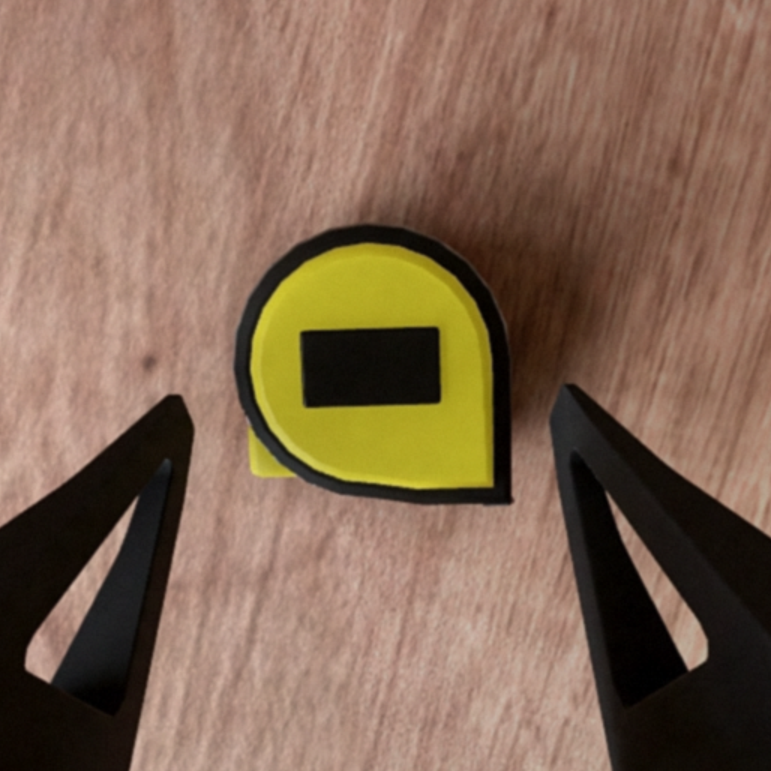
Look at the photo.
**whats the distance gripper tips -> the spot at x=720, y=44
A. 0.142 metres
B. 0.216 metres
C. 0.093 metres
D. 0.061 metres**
A. 0.142 metres

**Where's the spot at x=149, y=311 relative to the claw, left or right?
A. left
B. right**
A. left

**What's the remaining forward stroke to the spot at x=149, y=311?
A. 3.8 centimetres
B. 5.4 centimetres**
A. 3.8 centimetres

